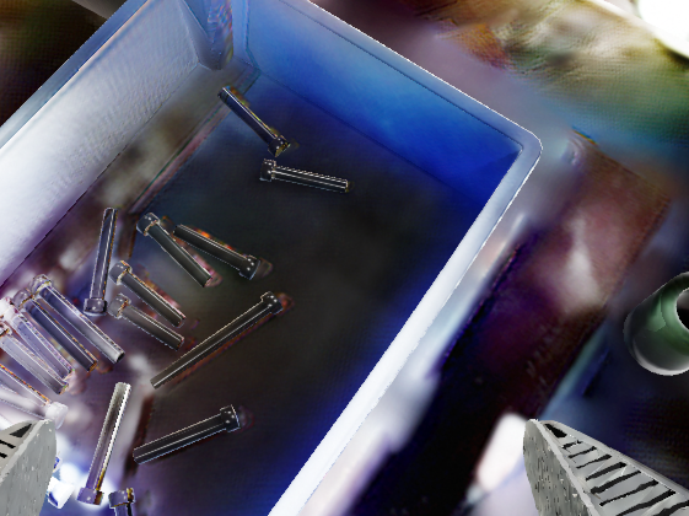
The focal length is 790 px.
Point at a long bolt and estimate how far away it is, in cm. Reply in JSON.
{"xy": [106, 236], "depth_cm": 39.6}
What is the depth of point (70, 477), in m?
0.357
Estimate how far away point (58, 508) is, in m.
0.349
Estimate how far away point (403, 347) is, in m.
0.314
